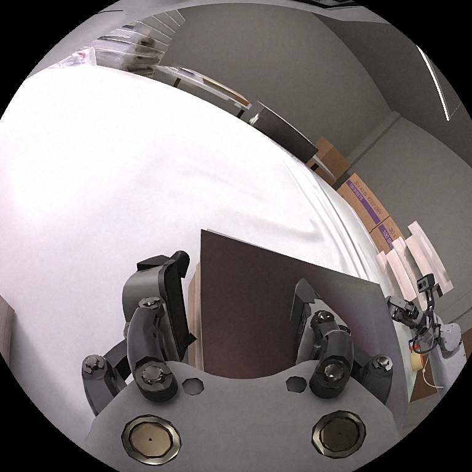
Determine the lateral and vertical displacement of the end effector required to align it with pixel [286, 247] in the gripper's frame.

Right 7.3 cm; down 1.7 cm

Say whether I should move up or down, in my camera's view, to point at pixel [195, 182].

Up

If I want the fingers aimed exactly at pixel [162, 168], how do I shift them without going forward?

Left 10.0 cm; up 9.9 cm

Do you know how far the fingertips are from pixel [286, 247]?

16.9 cm

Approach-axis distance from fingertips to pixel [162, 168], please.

12.2 cm

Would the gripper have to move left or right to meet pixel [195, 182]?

Left

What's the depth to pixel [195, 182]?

23.5 cm

